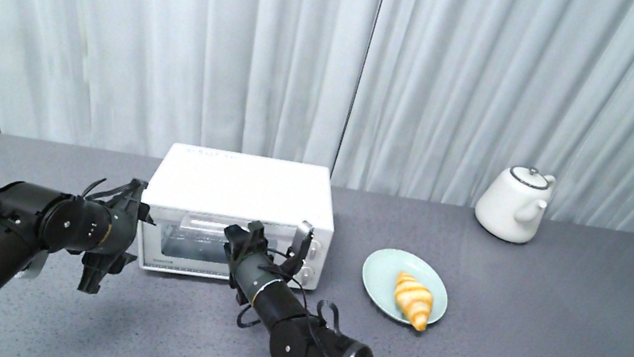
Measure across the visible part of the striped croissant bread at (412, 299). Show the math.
Physical size ≈ 7.3 cm
Opposite edges: (400, 309), (427, 288)
Size in pixels = √((427 - 400)² + (309 - 288)²) = 34 px
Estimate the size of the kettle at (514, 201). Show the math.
Physical size ≈ 22.7 cm
Opposite edges: (496, 237), (532, 166)
Size in pixels = √((532 - 496)² + (237 - 166)²) = 80 px
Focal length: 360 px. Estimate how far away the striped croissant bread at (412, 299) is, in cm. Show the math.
Depth = focal length × physical size / size in pixels = 360 × 7.3 / 34 = 77.3 cm
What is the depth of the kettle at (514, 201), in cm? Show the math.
Depth = focal length × physical size / size in pixels = 360 × 22.7 / 80 = 102.2 cm
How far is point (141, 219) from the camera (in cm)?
52.4
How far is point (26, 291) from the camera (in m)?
0.661
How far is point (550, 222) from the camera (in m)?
1.185
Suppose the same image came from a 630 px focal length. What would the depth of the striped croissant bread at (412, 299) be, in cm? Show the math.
Depth = focal length × physical size / size in pixels = 630 × 7.3 / 34 = 135.3 cm
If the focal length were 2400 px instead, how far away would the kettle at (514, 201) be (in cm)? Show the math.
Depth = focal length × physical size / size in pixels = 2400 × 22.7 / 80 = 681.0 cm
